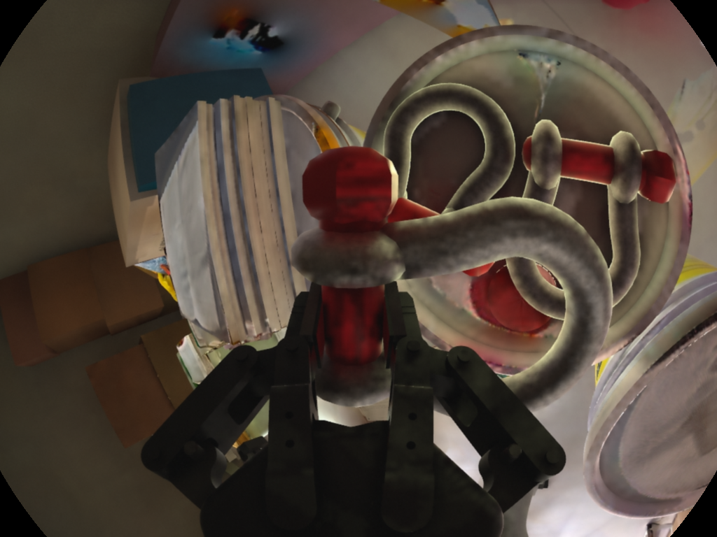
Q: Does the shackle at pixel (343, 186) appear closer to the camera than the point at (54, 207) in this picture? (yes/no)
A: Yes.
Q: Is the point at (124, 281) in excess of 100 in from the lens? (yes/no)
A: No.
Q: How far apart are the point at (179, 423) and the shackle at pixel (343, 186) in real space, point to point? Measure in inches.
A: 3.8
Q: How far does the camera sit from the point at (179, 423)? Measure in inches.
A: 2.7
